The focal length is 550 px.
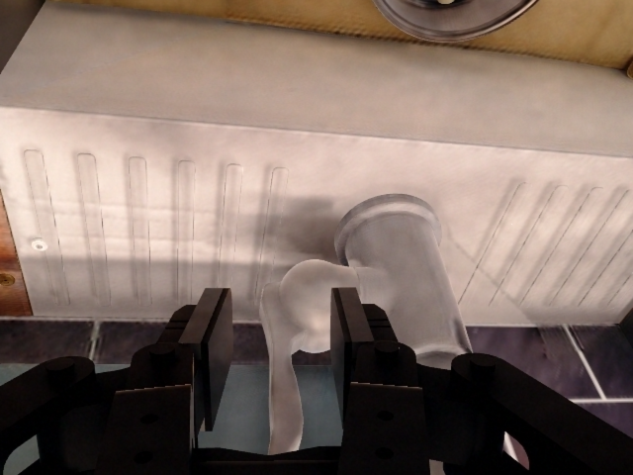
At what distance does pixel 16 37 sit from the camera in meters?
0.222

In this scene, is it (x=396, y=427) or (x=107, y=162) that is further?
(x=107, y=162)

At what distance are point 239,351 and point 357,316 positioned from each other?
147 millimetres

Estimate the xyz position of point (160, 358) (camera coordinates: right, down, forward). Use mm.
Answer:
(-31, 24, 110)

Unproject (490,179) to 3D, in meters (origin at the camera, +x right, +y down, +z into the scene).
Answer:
(0.075, -0.025, 0.239)

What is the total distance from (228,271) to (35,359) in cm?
9.4

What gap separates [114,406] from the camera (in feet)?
0.282

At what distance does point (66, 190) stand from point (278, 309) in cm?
9.6

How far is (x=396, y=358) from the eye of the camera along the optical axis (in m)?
0.112

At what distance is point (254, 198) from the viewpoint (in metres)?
0.231

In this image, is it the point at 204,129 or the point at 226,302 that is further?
the point at 204,129

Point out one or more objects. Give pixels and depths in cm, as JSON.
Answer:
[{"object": "tap lever", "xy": [285, 314], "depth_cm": 20.4}]

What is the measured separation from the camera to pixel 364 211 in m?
0.235

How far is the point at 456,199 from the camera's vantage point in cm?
24.4

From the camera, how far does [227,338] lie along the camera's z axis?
5.91 inches

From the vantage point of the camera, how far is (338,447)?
0.288ft

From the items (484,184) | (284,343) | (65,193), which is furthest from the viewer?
(484,184)

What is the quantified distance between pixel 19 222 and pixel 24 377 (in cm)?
14.2
